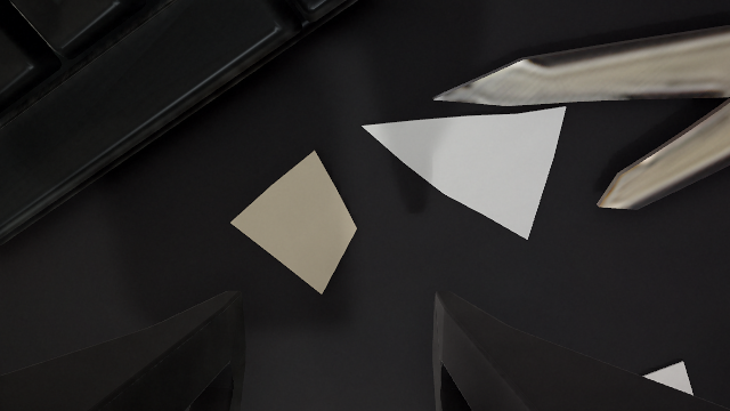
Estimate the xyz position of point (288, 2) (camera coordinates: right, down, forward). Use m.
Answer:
(-0.013, -0.033, 0.136)

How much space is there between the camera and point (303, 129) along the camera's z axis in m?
0.158

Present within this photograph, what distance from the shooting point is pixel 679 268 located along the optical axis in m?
0.172

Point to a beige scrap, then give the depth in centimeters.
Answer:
(303,196), 16.2 centimeters

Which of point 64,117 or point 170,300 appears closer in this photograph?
point 64,117

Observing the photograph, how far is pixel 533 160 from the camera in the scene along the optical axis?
0.524ft

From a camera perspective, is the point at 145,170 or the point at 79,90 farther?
the point at 145,170

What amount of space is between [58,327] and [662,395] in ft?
0.438

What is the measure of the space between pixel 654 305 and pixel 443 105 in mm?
64

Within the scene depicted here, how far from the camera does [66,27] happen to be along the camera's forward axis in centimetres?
13.2

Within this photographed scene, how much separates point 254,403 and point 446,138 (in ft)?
0.244

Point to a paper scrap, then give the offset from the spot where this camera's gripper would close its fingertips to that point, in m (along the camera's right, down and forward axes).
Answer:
[471, 168], offset (0.025, -0.028, 0.010)

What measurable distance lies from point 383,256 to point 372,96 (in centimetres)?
3.4

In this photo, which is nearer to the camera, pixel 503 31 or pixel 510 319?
pixel 503 31

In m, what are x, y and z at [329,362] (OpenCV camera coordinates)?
(-0.008, 0.034, 0.180)

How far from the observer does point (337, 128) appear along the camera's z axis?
158 millimetres

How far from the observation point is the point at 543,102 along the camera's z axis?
153 millimetres

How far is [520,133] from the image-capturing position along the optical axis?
15.7cm

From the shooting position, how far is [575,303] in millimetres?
175
